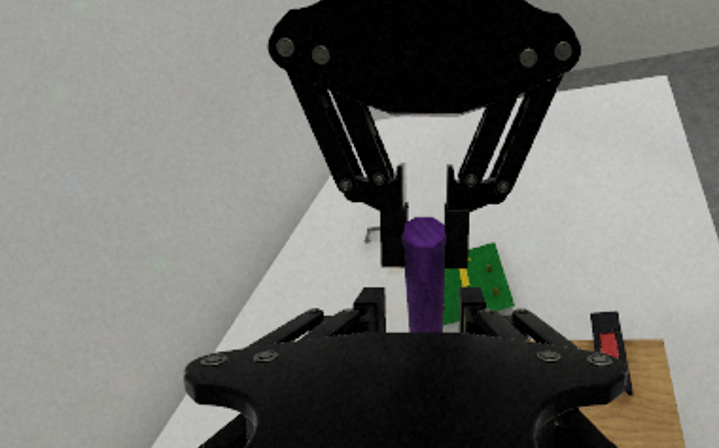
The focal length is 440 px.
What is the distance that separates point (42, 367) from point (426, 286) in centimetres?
35.8

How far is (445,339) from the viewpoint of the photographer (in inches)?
3.95

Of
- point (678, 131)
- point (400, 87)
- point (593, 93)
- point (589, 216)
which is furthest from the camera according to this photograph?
point (593, 93)

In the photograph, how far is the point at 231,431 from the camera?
0.340 feet

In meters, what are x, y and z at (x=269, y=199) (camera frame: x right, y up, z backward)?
(-0.100, 0.031, -0.603)

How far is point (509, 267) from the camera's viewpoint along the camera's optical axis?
1.360 feet

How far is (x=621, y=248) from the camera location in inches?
14.66

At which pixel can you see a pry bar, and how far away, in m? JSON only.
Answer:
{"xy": [420, 235], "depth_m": 0.139}

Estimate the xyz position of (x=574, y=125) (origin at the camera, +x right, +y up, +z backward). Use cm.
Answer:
(30.0, 13.4, -55.2)

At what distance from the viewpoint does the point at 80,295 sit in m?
0.412

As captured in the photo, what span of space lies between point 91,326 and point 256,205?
221 millimetres

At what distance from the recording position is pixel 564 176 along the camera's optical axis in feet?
1.581

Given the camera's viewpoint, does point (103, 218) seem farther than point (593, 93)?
No

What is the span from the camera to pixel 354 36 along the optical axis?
0.130 meters

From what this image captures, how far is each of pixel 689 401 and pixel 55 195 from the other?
498mm

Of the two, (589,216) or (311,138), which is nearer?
(589,216)

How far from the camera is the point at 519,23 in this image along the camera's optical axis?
120 millimetres

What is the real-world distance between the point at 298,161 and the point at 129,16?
252mm
